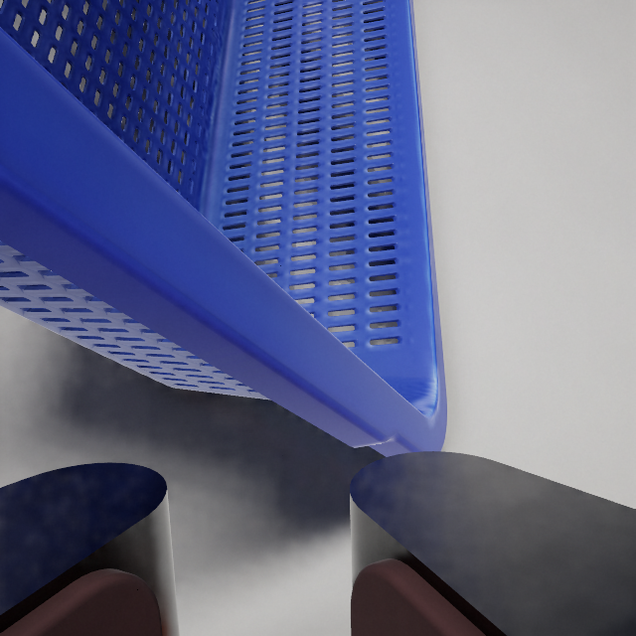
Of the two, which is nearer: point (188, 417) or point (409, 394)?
point (409, 394)

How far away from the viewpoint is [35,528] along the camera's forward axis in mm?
62

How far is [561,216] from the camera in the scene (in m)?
0.27

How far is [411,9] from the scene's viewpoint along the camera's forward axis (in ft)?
1.07

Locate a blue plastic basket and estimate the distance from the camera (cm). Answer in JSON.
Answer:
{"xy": [148, 269], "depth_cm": 8.4}

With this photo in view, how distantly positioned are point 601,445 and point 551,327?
0.166ft

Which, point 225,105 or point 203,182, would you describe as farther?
point 225,105

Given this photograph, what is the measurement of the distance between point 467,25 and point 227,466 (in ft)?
0.88

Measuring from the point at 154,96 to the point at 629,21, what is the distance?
0.25m

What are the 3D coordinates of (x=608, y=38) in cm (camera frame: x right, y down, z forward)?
(15.4, -14.8, 31.7)

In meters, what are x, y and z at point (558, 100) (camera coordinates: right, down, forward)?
(0.121, -0.109, 0.301)

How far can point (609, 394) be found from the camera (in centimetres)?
23.2

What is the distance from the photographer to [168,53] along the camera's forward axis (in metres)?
0.29

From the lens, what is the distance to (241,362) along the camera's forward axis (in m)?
0.11

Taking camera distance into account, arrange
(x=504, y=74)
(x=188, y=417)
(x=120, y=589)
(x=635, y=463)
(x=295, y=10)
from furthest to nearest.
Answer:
(x=295, y=10) → (x=504, y=74) → (x=188, y=417) → (x=635, y=463) → (x=120, y=589)

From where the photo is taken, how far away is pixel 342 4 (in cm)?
33.2

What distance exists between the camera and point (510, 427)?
0.756ft

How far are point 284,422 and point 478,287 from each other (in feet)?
0.33
